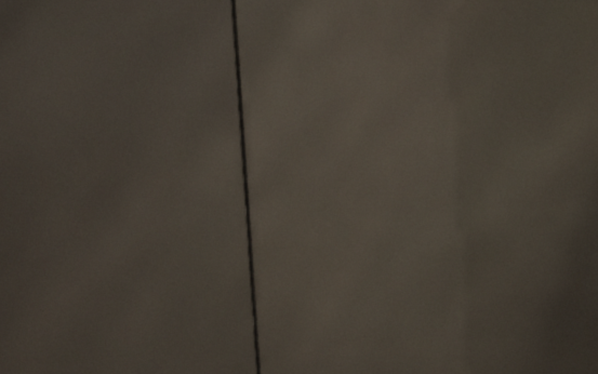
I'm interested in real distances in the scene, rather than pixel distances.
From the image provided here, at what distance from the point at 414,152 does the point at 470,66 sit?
0.215 ft

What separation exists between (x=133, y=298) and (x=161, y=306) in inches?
0.74

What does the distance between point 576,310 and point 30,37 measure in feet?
1.293

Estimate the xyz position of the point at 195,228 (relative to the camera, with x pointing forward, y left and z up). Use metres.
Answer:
(0.685, 0.067, -0.027)

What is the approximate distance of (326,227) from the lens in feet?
2.253

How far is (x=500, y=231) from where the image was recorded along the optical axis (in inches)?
27.16

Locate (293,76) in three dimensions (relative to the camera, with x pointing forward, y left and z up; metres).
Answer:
(0.675, 0.003, 0.071)

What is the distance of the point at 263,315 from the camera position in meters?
0.692

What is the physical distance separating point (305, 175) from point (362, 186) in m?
0.038

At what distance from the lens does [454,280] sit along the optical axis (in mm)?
693

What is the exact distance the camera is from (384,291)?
0.692 m

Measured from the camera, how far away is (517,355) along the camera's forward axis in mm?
699

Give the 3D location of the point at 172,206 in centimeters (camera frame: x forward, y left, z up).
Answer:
(68.3, 8.1, -1.3)

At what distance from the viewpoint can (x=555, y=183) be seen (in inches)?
27.06

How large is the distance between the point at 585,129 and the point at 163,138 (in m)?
0.271

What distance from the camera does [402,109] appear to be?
0.679 metres

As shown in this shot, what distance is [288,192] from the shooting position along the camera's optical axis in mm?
684

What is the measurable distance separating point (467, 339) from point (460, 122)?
143 mm
